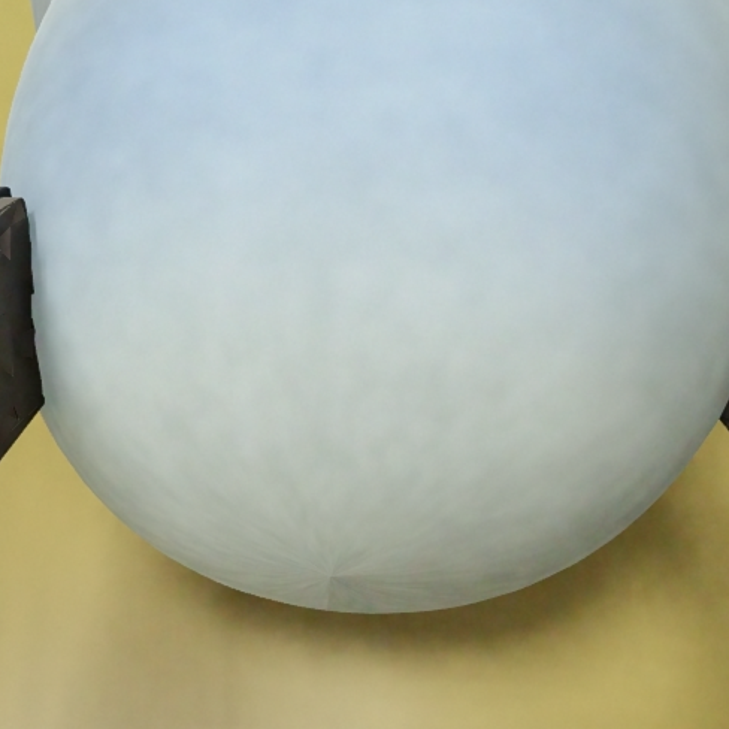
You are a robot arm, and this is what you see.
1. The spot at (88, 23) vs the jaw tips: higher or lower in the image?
Higher.
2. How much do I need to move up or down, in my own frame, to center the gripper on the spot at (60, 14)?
0.031 m up.
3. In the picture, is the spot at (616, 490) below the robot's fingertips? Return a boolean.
True.
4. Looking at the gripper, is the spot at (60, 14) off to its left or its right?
Left.
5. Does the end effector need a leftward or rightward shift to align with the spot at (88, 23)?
Left.
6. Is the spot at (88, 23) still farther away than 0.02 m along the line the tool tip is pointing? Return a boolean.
False
